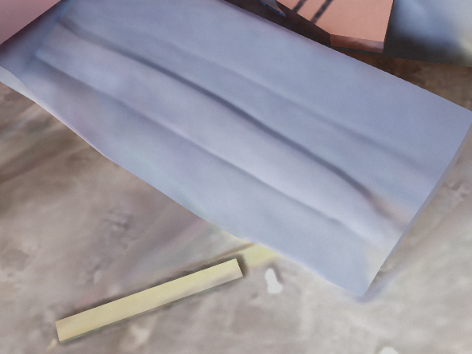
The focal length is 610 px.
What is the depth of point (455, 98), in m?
0.733
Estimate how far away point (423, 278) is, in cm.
61.2
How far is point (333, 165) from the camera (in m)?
0.597
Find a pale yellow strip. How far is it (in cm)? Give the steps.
Pixel: (205, 283)
Opposite edges: (57, 332), (239, 267)
Size in the image = sqrt((239 - 57)^2 + (332 - 267)^2) = 193 px
Actual size: about 18.3 cm
Depth = focal length * actual size / size in the image = 610 * 18.3 / 193 = 57.8 cm
